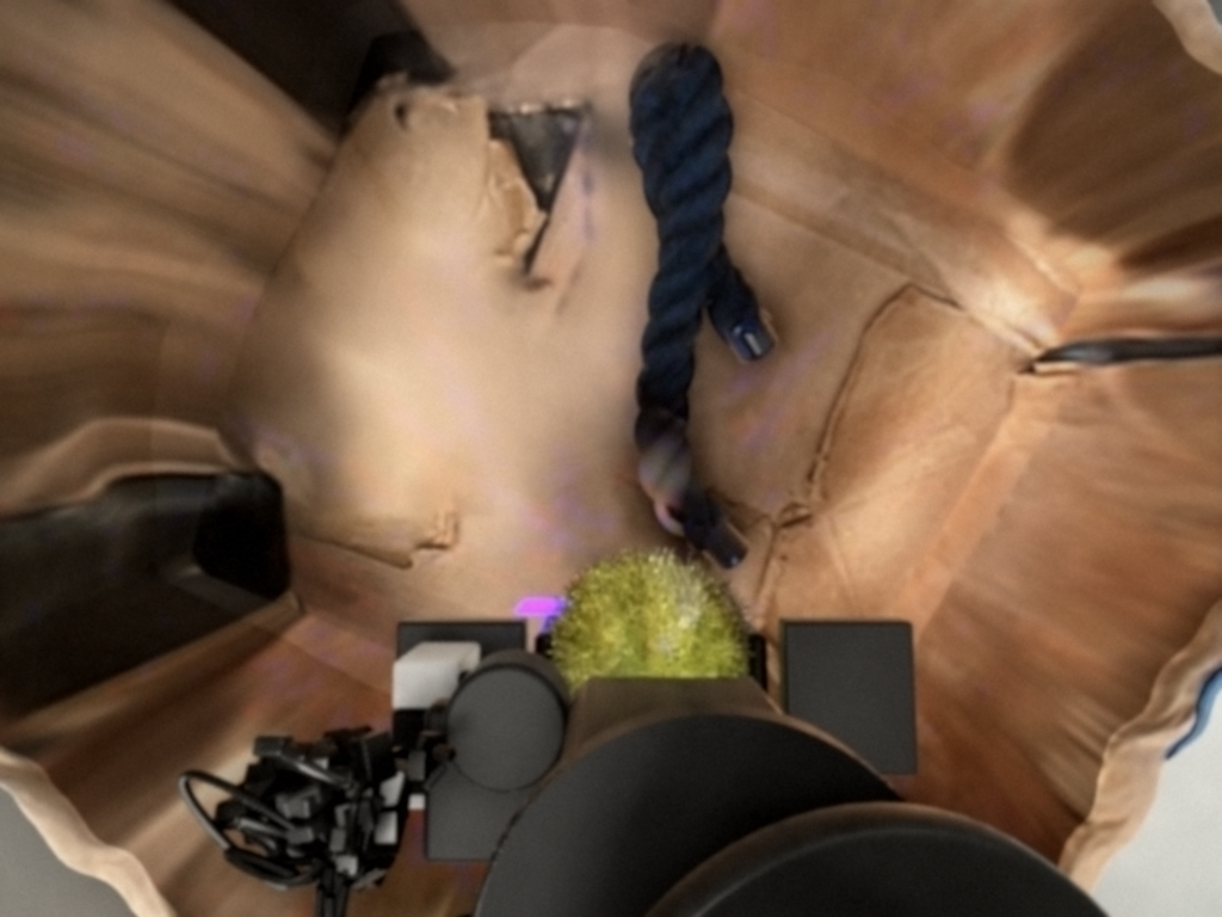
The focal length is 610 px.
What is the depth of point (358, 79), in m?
0.181
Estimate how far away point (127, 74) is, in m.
0.101
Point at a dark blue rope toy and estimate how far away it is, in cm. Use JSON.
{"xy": [690, 140], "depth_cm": 16.9}
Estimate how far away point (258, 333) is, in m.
0.196
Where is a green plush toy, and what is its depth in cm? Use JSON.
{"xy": [633, 632], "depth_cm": 12.7}
